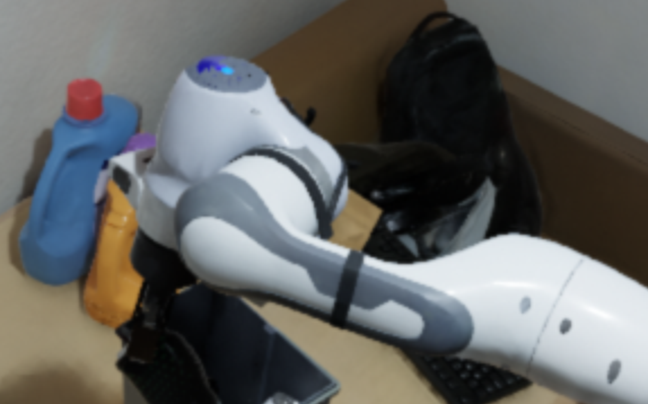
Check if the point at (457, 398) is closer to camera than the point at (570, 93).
yep
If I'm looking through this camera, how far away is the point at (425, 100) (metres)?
2.38
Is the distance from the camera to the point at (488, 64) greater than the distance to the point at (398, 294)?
yep
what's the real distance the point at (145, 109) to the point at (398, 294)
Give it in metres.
1.39
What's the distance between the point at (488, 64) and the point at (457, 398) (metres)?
0.82
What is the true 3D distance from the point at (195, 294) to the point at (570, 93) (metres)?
1.34
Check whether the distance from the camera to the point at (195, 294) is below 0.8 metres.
nope
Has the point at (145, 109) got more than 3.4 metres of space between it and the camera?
nope
